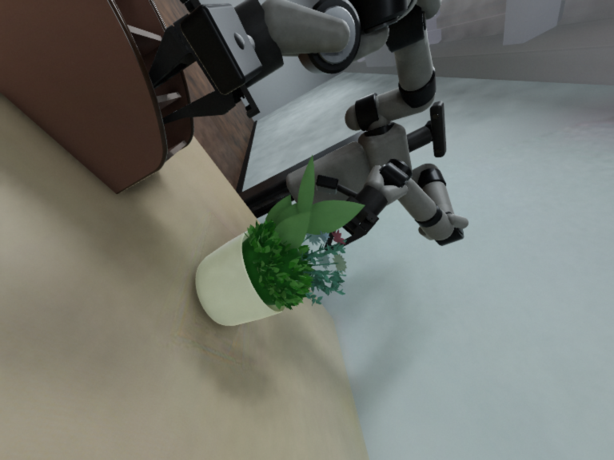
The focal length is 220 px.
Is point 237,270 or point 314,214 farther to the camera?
point 314,214

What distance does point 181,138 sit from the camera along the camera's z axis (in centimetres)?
29.8

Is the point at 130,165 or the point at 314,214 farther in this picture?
the point at 314,214

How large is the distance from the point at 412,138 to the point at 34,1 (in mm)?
805

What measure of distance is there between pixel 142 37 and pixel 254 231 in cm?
21.7

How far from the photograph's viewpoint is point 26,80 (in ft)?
0.574

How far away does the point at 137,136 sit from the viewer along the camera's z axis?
20.7 centimetres

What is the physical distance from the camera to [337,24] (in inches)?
7.71

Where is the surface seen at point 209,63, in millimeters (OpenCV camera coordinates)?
(-63, -107, 142)

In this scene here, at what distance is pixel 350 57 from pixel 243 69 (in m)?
0.136

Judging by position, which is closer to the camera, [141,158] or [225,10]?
[225,10]

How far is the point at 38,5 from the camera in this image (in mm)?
154

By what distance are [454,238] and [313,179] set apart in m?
0.537

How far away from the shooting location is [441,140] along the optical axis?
734mm

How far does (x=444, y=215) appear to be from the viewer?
569 mm

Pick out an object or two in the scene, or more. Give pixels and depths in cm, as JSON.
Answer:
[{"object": "potted plant", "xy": [259, 283], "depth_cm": 26.3}]

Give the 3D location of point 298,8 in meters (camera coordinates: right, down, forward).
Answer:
(-0.007, -0.193, 0.192)

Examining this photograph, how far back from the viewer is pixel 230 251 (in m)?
0.274
